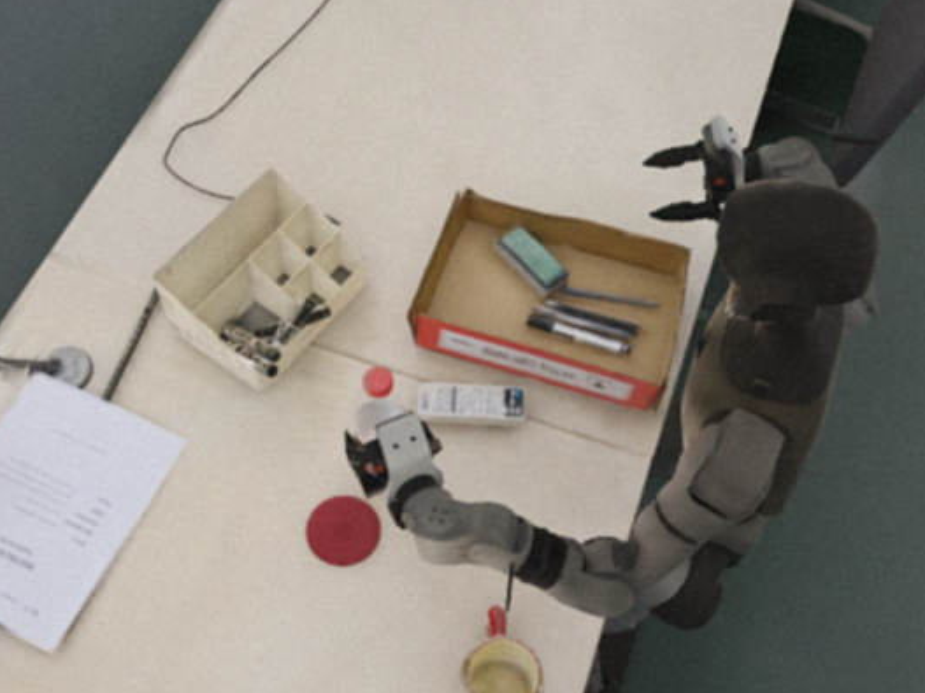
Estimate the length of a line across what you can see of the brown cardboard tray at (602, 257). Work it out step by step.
Real span ≈ 35.0 cm
Edges: (427, 263), (679, 333)
Span in pixels = √((679 - 427)² + (333 - 263)²) = 262 px
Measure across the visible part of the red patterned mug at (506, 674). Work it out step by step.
Real span ≈ 9.1 cm
Edges: (466, 656), (543, 691)
Span in pixels = √((543 - 466)² + (691 - 656)²) = 85 px
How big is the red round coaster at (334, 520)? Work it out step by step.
Real span ≈ 9.0 cm
Edges: (305, 530), (380, 530)
Span in pixels = 380 - 305 = 75 px
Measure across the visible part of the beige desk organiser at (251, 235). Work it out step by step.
Real span ≈ 24.0 cm
Edges: (195, 347), (322, 212)
Span in pixels = √((322 - 195)² + (347 - 212)²) = 185 px
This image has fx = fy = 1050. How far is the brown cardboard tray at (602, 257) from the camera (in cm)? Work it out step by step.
Depth = focal length · real span / span in pixels = 1050 · 35.0 / 262 = 140.3 cm
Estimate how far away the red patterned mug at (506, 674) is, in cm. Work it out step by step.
Depth = focal length · real span / span in pixels = 1050 · 9.1 / 85 = 112.4 cm
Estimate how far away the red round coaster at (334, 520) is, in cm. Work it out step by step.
Depth = focal length · real span / span in pixels = 1050 · 9.0 / 75 = 126.0 cm
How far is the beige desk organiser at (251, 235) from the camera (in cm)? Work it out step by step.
Depth = focal length · real span / span in pixels = 1050 · 24.0 / 185 = 136.2 cm
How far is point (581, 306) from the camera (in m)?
1.439
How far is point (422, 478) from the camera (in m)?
1.121
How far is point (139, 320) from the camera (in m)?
1.360
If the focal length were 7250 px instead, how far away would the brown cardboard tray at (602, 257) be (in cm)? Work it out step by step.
Depth = focal length · real span / span in pixels = 7250 · 35.0 / 262 = 968.5 cm
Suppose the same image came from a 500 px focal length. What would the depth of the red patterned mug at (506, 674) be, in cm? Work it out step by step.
Depth = focal length · real span / span in pixels = 500 · 9.1 / 85 = 53.5 cm
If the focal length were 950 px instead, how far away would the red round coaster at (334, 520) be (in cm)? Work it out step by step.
Depth = focal length · real span / span in pixels = 950 · 9.0 / 75 = 114.0 cm
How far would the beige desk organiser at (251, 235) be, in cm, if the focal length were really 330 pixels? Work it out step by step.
Depth = focal length · real span / span in pixels = 330 · 24.0 / 185 = 42.8 cm
